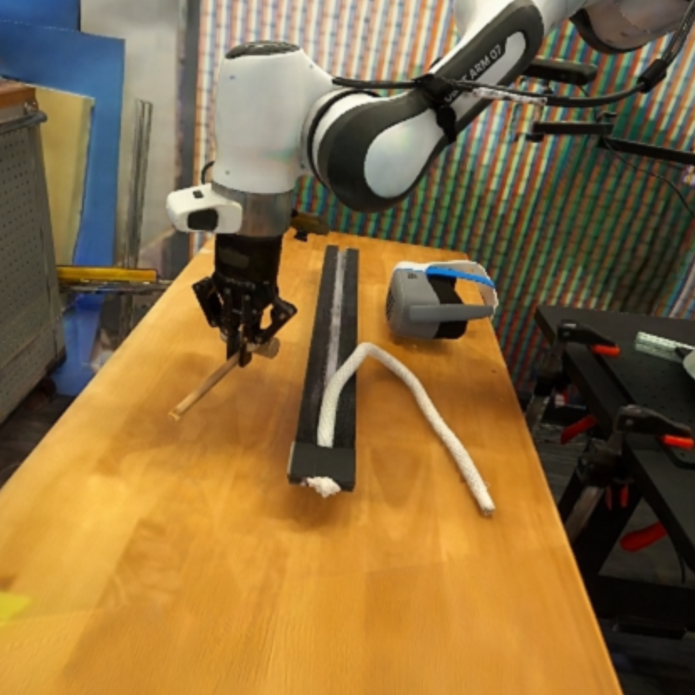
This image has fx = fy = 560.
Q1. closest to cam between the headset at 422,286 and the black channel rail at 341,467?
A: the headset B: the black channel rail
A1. B: the black channel rail

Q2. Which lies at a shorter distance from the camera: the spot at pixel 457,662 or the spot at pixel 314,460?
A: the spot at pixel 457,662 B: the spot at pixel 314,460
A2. A: the spot at pixel 457,662

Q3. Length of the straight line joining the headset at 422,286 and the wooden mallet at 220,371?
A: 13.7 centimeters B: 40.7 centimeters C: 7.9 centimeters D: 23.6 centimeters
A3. B: 40.7 centimeters

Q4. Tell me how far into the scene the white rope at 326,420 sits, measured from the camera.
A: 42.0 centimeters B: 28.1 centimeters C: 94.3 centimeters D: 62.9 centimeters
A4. D: 62.9 centimeters

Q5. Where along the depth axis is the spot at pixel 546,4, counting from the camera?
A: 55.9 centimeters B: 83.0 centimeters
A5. A: 55.9 centimeters

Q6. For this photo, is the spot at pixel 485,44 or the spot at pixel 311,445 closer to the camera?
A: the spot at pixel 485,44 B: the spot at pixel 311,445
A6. A: the spot at pixel 485,44

